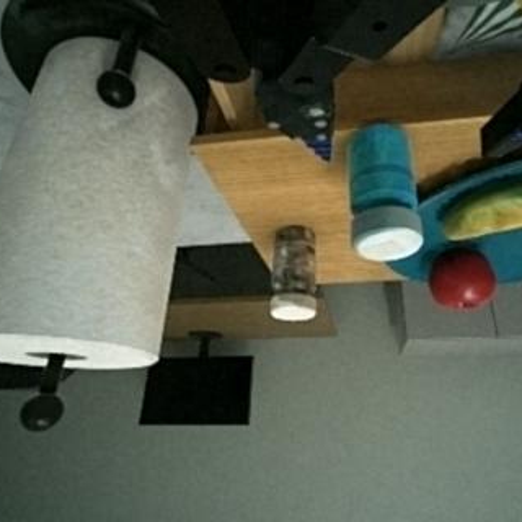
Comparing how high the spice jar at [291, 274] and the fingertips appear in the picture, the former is lower.
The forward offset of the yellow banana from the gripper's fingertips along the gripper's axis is 10.3 cm.
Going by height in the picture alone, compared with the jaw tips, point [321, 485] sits lower.
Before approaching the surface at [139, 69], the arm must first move 20.5 cm to the left and 12.8 cm up.
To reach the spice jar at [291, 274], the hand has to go left.
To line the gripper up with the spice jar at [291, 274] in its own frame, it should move 7.0 cm to the left and 5.7 cm down.
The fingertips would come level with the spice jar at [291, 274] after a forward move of 17.3 cm.
